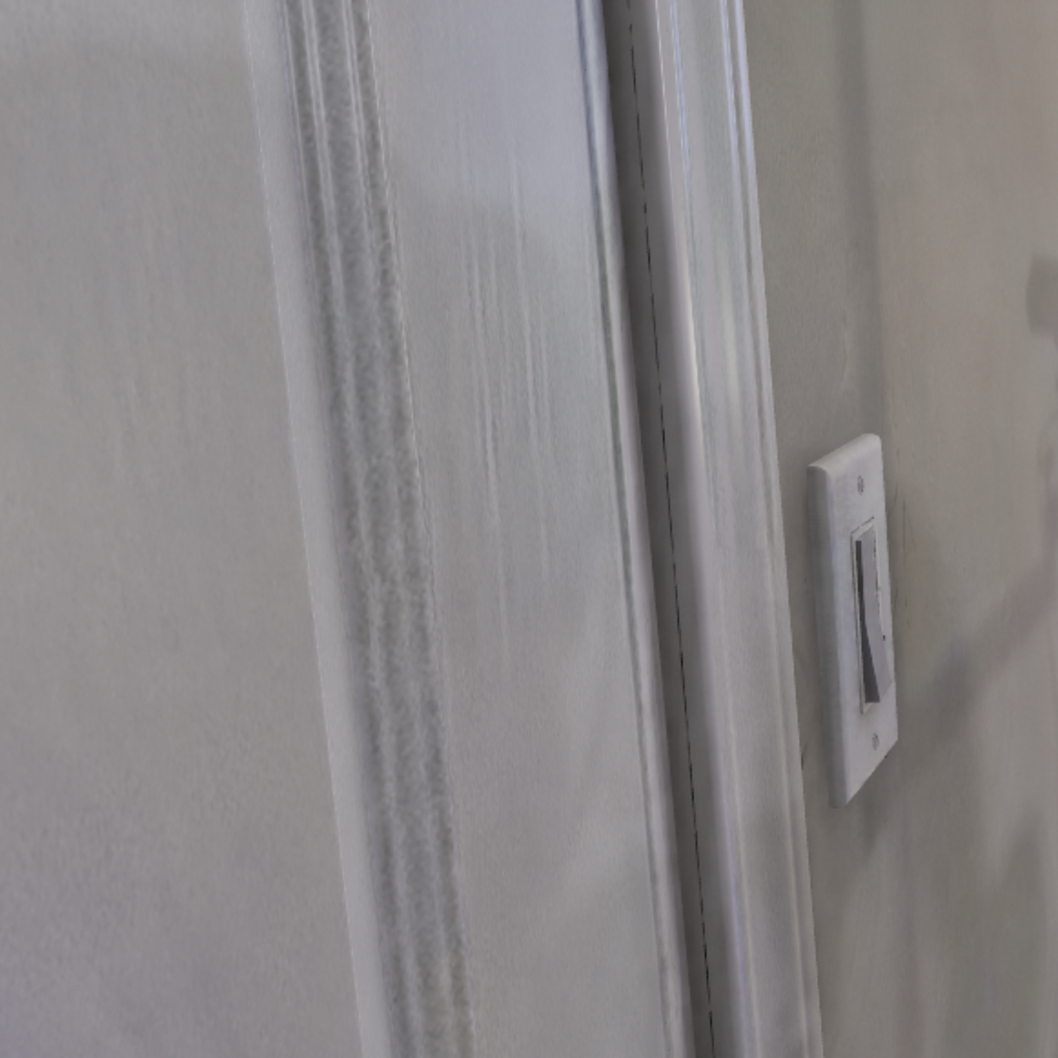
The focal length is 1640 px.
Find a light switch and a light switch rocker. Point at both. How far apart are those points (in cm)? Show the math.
Light switch: pixel (864, 736), depth ≈ 59.6 cm
Light switch rocker: pixel (873, 632), depth ≈ 59.8 cm
Gap in the image plane ≈ 3.8 cm
Depth gap = 59.8 - 59.6 = 0.2 cm
Distance = √(gap in the image plane² + depth gap²) = √(3.8² + 0.2²) = 3.8 cm
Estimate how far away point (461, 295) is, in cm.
37.2
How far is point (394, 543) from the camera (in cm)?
35.4
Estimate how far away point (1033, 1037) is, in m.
0.916
